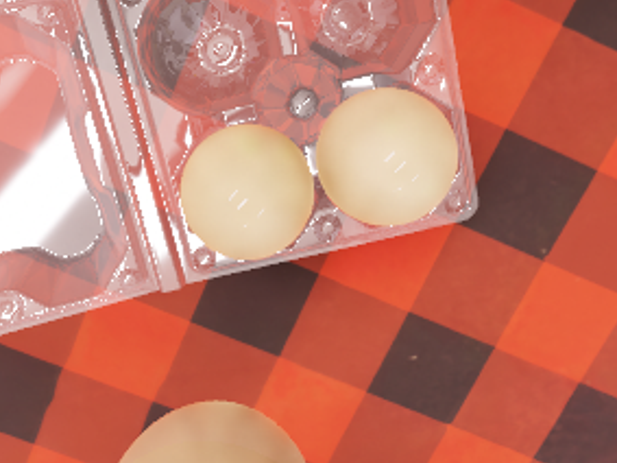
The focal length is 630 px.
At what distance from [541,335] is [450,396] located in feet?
0.150

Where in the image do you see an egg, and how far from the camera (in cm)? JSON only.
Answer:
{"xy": [247, 202], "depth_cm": 18.1}

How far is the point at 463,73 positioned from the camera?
0.806 ft

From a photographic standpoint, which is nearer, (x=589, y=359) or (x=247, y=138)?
(x=247, y=138)

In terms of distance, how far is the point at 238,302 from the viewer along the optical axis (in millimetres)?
260

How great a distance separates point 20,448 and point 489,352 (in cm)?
20.7

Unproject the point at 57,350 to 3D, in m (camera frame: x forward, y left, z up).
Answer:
(0.260, 0.106, -0.050)

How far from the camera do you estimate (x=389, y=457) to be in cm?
27.9

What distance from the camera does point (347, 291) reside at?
10.30 inches

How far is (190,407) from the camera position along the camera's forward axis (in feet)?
0.425

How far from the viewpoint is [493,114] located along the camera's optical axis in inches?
9.83

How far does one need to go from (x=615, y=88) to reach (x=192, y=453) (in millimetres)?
216

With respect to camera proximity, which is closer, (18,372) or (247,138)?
(247,138)

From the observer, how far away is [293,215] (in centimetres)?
19.3

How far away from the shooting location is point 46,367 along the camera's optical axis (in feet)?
0.858

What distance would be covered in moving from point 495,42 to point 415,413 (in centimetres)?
15.4

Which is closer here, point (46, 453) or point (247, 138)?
point (247, 138)

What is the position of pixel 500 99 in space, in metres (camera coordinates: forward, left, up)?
(0.249, -0.072, 0.050)
